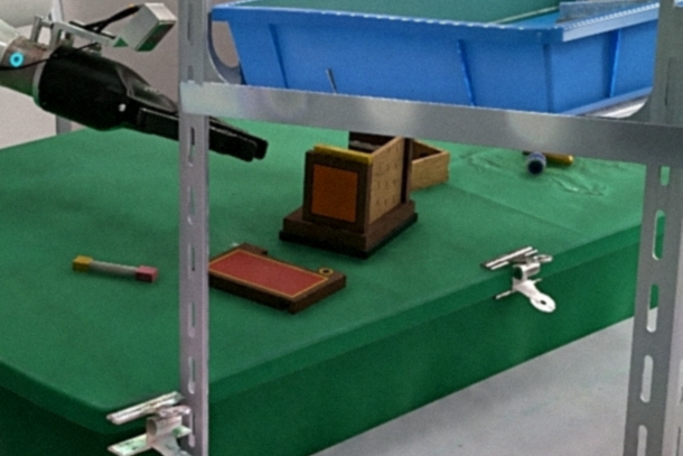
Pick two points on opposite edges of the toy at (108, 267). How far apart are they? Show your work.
Real size: about 8.6 cm
Endpoints: (72, 262), (157, 276)
Size in pixels = sqrt((157 - 72)^2 + (276 - 262)^2) = 86 px
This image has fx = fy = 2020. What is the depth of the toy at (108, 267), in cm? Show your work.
Distance from the camera = focal length * real size / size in pixels = 2020 * 8.6 / 86 = 202.0 cm
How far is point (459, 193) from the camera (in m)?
2.224
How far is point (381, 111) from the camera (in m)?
1.477
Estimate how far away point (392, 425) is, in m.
1.949
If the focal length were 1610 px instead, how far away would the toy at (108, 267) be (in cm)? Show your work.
Distance from the camera = focal length * real size / size in pixels = 1610 * 8.6 / 86 = 161.0 cm
